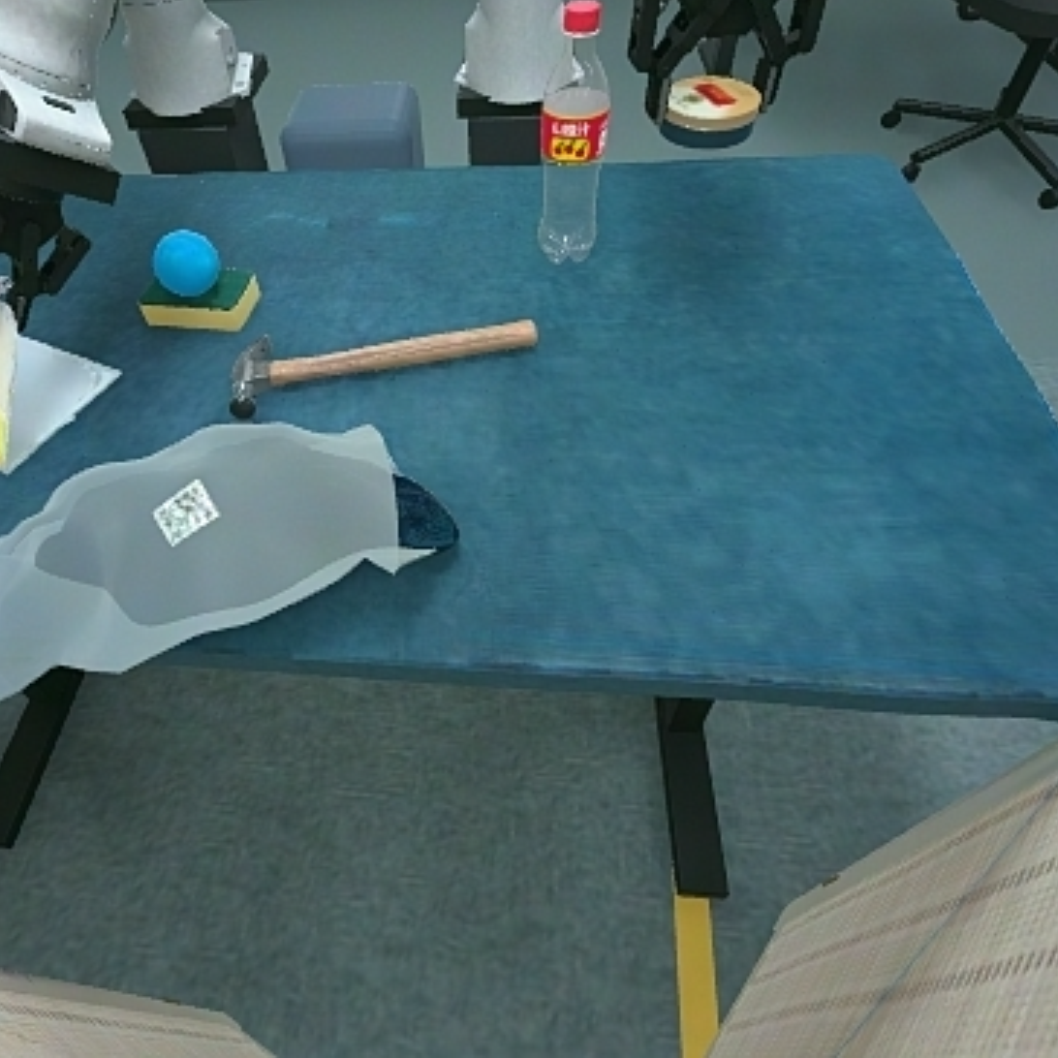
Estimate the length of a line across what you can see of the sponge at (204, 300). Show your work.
Actual size ≈ 11.9 cm
Endpoints: (140, 300), (257, 300)
Apparent size = 257 - 140 = 117 px
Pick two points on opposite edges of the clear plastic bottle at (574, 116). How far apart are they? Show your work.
Actual size ≈ 20.8 cm
Endpoints: (571, 258), (577, 35)
Apparent size = √((577 - 571)² + (258 - 35)²) = 223 px
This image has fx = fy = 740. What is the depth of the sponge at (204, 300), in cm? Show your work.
Distance from the camera = focal length × actual size / apparent size = 740 × 11.9 / 117 = 75.3 cm
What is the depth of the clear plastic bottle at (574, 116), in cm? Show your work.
Distance from the camera = focal length × actual size / apparent size = 740 × 20.8 / 223 = 69.0 cm
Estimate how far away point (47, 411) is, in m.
0.710
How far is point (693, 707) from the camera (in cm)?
112.3
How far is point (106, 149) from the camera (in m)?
0.545
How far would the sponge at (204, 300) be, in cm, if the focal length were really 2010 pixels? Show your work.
Distance from the camera = focal length × actual size / apparent size = 2010 × 11.9 / 117 = 204.4 cm
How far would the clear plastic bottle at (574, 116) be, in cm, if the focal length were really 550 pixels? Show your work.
Distance from the camera = focal length × actual size / apparent size = 550 × 20.8 / 223 = 51.3 cm
